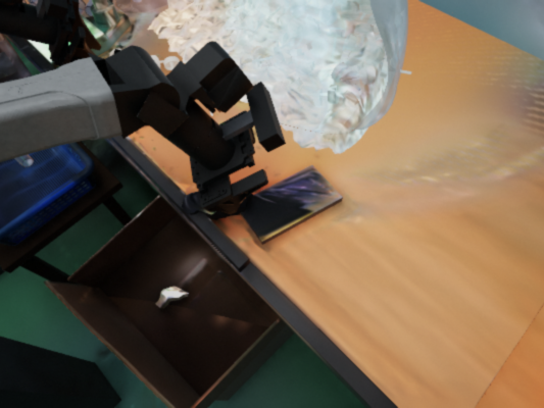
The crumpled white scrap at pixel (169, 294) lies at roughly 77.1 cm from the camera.
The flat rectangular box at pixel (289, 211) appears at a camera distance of 60.9 cm.
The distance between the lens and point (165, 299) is 77.0 cm.
